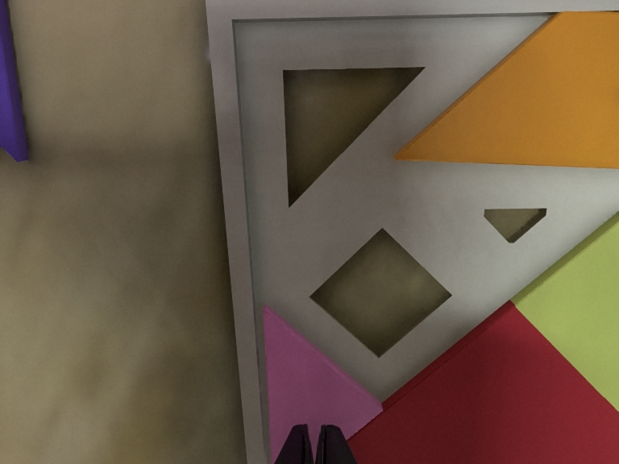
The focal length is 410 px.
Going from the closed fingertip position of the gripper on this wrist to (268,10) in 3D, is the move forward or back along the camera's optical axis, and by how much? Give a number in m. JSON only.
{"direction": "back", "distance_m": 0.017}

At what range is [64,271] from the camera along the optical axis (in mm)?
98

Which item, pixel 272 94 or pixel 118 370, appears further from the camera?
pixel 118 370

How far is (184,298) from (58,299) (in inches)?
1.22

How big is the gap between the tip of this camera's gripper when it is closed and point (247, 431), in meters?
0.020

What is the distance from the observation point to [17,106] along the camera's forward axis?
86 mm

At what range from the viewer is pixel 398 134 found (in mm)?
85

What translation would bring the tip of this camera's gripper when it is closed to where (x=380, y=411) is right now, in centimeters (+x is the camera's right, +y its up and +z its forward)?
(1.7, 0.5, 0.9)

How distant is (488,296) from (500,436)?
0.038 meters

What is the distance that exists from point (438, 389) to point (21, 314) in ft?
0.342

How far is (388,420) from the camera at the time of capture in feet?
0.336

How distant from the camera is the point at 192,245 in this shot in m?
0.096

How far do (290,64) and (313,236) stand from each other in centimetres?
3.6

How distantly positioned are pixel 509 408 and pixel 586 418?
0.064ft

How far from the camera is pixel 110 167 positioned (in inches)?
3.58

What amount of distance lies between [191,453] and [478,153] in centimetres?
10.7

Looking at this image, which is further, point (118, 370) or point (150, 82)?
point (118, 370)

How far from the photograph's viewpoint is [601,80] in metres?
0.079

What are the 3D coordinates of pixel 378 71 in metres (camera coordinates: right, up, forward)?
(0.014, 0.033, 0.085)

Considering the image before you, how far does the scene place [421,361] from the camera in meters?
0.101

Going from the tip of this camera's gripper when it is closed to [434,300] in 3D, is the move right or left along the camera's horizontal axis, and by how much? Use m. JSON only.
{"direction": "right", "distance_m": 0.030}

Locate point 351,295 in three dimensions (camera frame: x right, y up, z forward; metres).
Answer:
(0.010, -0.015, 0.100)

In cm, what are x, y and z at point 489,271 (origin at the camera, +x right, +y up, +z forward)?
(4.1, -0.9, 9.4)

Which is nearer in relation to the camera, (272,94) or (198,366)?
(272,94)

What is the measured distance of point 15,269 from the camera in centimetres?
9.8
